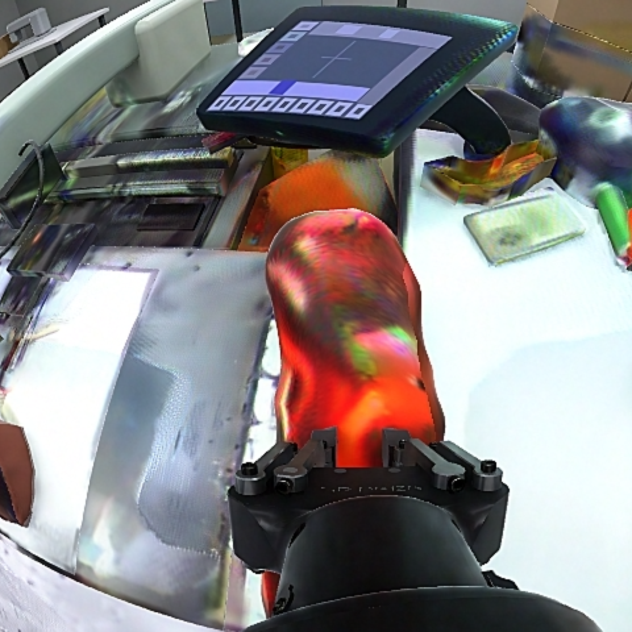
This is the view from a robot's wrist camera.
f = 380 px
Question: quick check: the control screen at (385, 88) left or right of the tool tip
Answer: right

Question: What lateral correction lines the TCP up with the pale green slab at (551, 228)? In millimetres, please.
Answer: right: 279

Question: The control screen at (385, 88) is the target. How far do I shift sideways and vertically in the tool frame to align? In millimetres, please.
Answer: right: 30; up: 295

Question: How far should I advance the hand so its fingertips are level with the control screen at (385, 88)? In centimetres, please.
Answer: 9.0

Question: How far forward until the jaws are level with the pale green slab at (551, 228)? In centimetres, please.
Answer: 22.9

